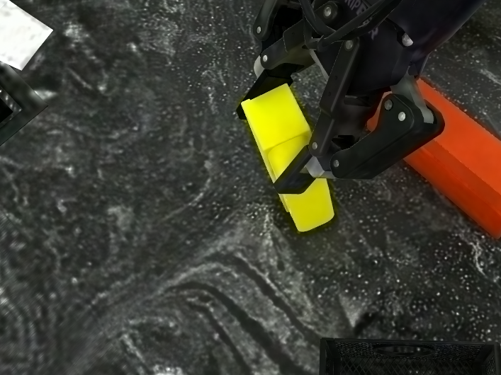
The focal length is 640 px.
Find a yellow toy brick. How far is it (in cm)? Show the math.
Location: (274, 119)
Opposite edges: (256, 142), (306, 121)
Apparent size = √((306 − 256)² + (142 − 121)²) = 54 px
True size ≈ 3.4 cm
Depth = focal length × true size ÷ apparent size = 640 × 3.4 ÷ 54 = 40.3 cm
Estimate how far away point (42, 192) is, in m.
0.509
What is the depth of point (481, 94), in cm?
48.8
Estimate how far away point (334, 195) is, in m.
0.471
